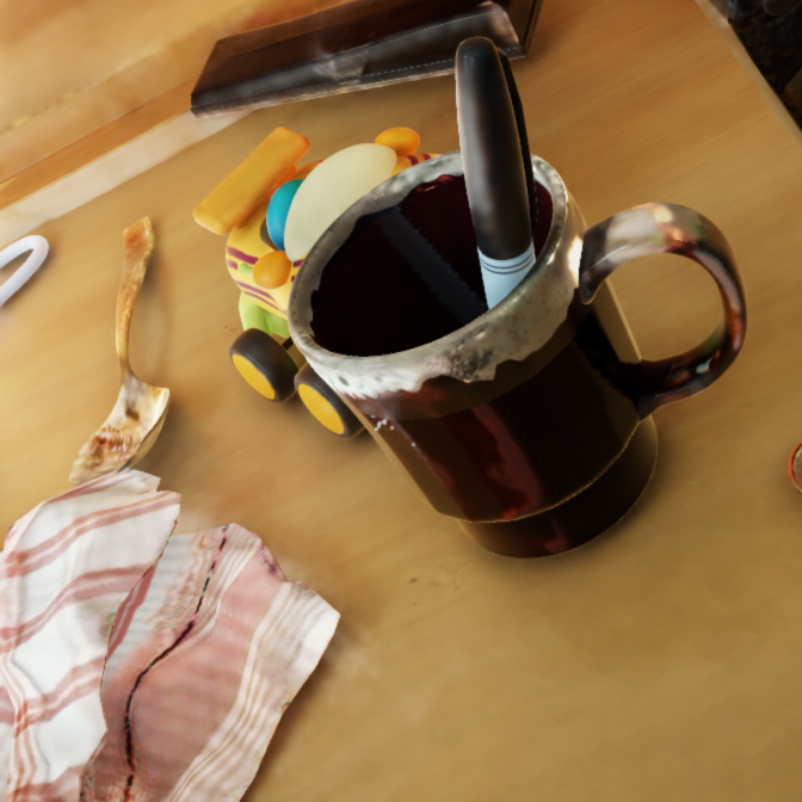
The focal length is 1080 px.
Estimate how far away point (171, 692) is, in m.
0.296
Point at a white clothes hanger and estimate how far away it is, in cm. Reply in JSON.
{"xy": [30, 264], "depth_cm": 55.7}
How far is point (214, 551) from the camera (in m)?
0.335
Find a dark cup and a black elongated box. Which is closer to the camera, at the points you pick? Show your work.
Dark cup: at (394, 340), depth ~ 29.6 cm
Black elongated box: at (266, 75), depth ~ 53.9 cm
Depths: 29.6 < 53.9
Answer: dark cup
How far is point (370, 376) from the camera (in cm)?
23.3
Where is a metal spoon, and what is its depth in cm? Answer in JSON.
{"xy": [141, 420], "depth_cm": 41.5}
